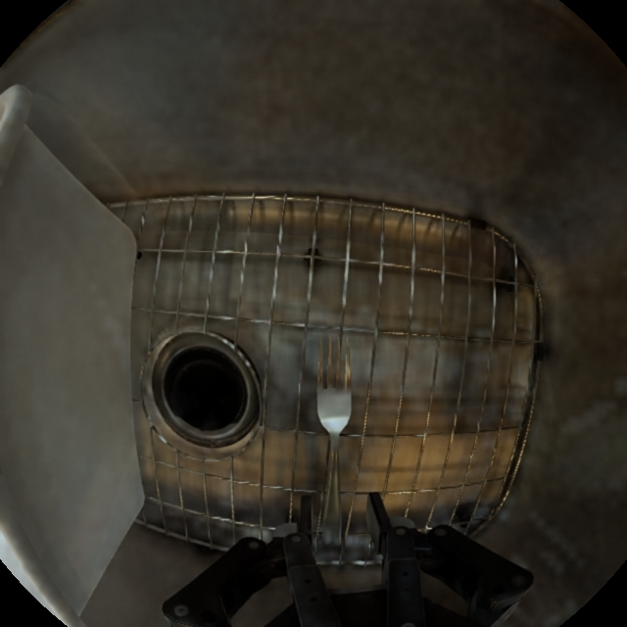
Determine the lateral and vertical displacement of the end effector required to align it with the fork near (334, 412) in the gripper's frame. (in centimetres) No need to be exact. left by 0 cm / up by 4 cm
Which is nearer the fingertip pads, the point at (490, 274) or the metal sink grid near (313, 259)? the metal sink grid near (313, 259)
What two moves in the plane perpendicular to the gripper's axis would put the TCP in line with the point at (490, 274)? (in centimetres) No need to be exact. right by 16 cm / up by 16 cm
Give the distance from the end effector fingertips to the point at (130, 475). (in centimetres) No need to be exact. 18 cm
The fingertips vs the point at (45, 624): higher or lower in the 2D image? higher
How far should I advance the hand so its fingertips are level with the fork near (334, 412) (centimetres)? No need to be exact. 6 cm
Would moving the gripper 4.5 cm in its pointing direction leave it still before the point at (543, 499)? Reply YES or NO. NO
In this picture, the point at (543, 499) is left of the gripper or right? right
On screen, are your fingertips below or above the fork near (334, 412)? below
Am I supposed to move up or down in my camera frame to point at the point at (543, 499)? down
